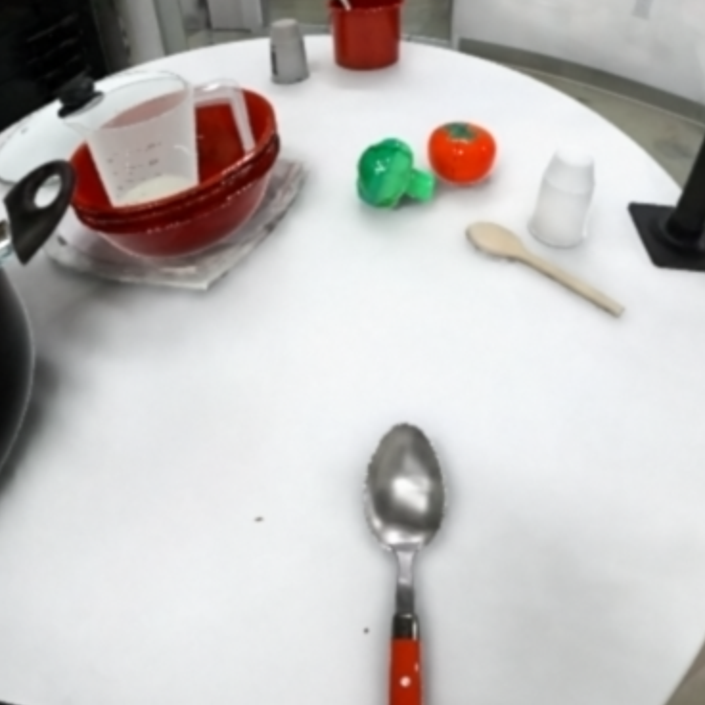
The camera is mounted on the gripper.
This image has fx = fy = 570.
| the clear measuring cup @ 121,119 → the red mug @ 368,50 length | 316 mm |
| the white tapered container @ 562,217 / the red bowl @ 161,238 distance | 276 mm |
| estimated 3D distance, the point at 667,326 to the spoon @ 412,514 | 223 mm |
